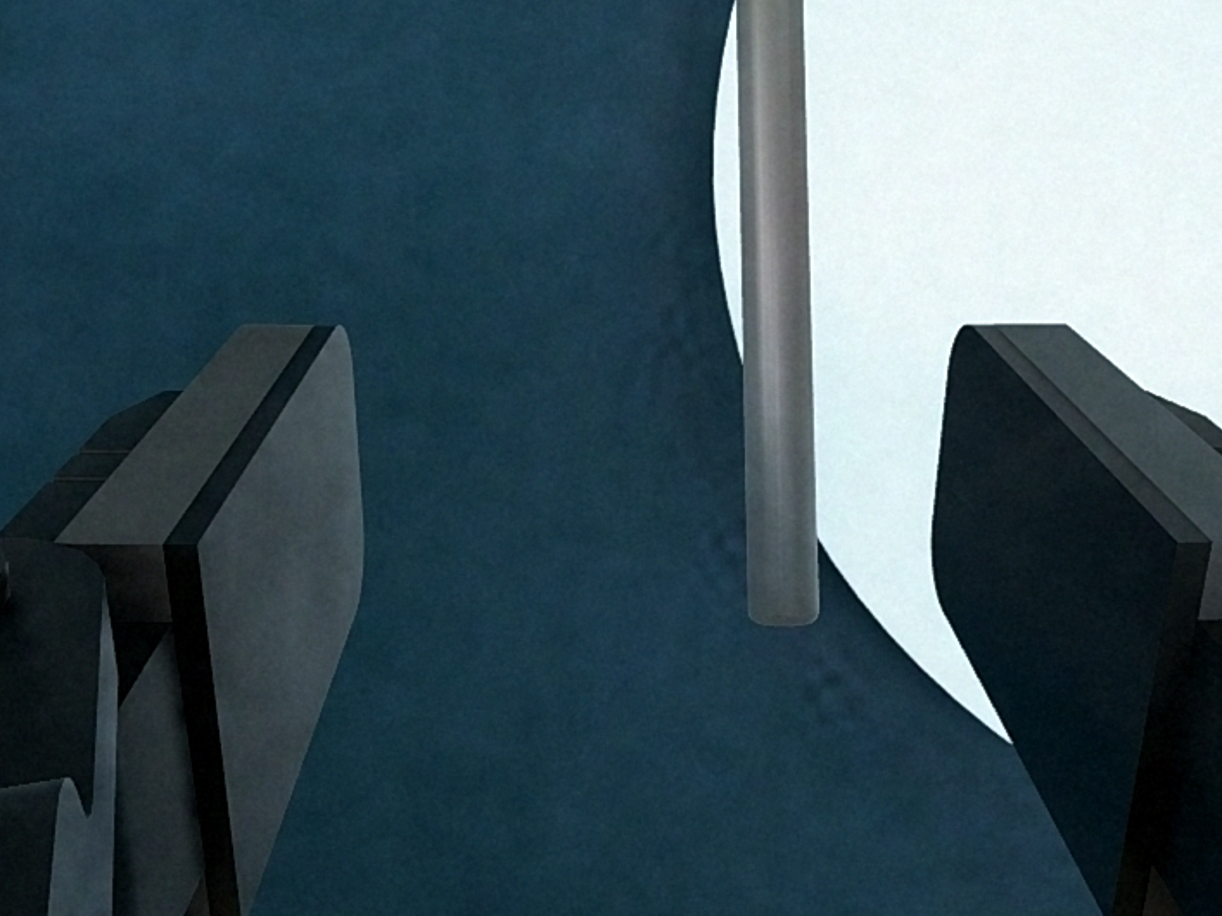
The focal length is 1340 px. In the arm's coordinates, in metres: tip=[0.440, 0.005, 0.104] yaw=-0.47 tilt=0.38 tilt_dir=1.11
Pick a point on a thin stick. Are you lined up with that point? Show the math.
Thin stick: pixel (778, 469)
Going straight down, the gripper lands at: (619, 454)
Offset right in the image ≈ 0.011 m
Offset up in the image ≈ 0.000 m
Image right, in the arm's axes = (cos(yaw), sin(yaw)) = (cos(-0.47), sin(-0.47)) = (0.892, -0.453)
Image up, in the arm's axes = (-sin(yaw), cos(yaw)) = (0.453, 0.892)
Move = offset right × image right + offset up × image up = 0.011 × (0.892, -0.453) + 0.000 × (0.453, 0.892) = (0.010, -0.005) m
New position = tip + move = (0.440, 0.005) + (0.010, -0.005) = (0.450, 0.000) m
Distance to move = √(0.010² + (-0.005)²) = 0.011 m
Lined up (within 0.02 m)? 0.011 < 0.02, so yes
